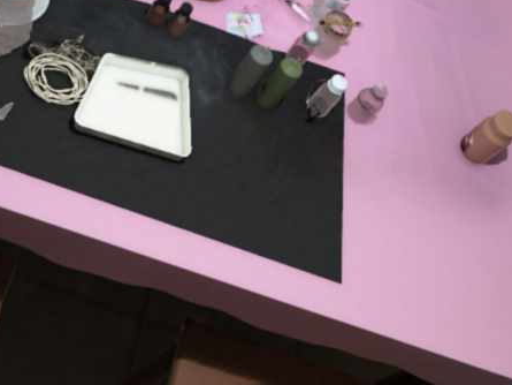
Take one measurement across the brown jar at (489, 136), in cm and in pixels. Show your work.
True span ≈ 6.0 cm
Endpoints: (479, 122), (501, 151)
Apparent span = √((501 - 479)² + (151 - 122)²) = 36 px
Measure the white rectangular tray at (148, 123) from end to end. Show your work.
True span ≈ 16.1 cm
Endpoints: (88, 87), (189, 117)
Apparent span = √((189 - 88)² + (117 - 87)²) = 105 px
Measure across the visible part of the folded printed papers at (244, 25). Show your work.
True span ≈ 6.4 cm
Endpoints: (226, 23), (262, 27)
Apparent span = √((262 - 226)² + (27 - 23)²) = 36 px
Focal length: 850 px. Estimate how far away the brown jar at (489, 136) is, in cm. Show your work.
Depth = focal length × true span / apparent span = 850 × 6.0 / 36 = 141.7 cm
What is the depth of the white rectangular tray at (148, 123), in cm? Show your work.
Depth = focal length × true span / apparent span = 850 × 16.1 / 105 = 130.3 cm
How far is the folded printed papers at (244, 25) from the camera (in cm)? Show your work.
Depth = focal length × true span / apparent span = 850 × 6.4 / 36 = 151.1 cm
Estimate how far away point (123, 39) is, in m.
1.358
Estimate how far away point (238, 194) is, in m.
1.300
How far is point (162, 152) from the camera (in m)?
1.269
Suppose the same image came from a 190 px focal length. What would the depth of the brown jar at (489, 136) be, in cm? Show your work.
Depth = focal length × true span / apparent span = 190 × 6.0 / 36 = 31.7 cm
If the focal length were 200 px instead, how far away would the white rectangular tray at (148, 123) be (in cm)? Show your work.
Depth = focal length × true span / apparent span = 200 × 16.1 / 105 = 30.7 cm
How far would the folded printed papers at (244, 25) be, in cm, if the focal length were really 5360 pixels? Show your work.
Depth = focal length × true span / apparent span = 5360 × 6.4 / 36 = 952.9 cm
